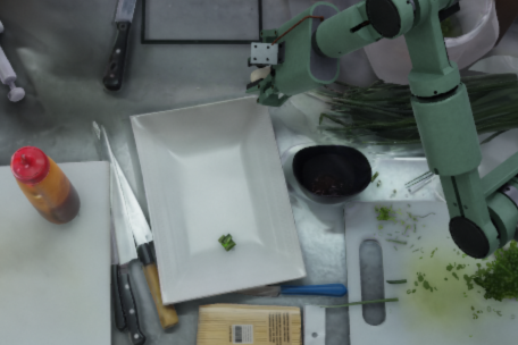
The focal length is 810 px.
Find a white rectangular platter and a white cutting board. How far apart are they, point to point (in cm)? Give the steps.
White rectangular platter: at (195, 153), depth ≈ 125.5 cm
White cutting board: at (442, 297), depth ≈ 119.9 cm
Offset in the image plane ≈ 42.6 cm
Depth offset = 125.5 - 119.9 = 5.6 cm
Total distance = √(offset in the image plane² + depth offset²) = √(42.6² + 5.6²) = 43.0 cm
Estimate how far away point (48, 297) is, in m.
1.18
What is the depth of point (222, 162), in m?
1.25
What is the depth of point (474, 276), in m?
1.21
